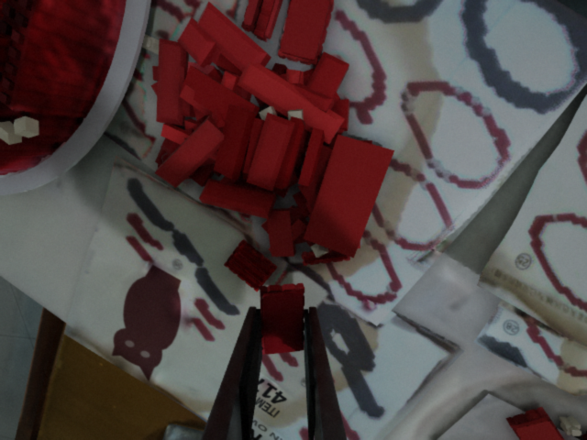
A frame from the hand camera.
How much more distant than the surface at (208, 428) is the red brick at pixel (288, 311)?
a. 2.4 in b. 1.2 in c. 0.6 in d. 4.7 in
a
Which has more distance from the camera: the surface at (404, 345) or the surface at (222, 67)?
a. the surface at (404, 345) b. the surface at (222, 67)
a
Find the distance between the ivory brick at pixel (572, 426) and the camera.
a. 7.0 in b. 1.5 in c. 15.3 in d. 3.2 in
a
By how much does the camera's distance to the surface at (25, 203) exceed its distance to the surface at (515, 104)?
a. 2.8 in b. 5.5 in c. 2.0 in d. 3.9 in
d
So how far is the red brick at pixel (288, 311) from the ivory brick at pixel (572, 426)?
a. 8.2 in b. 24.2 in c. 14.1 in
a
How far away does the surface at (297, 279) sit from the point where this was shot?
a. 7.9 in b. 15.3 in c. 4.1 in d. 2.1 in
a
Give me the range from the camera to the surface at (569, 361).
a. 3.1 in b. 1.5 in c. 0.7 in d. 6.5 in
d
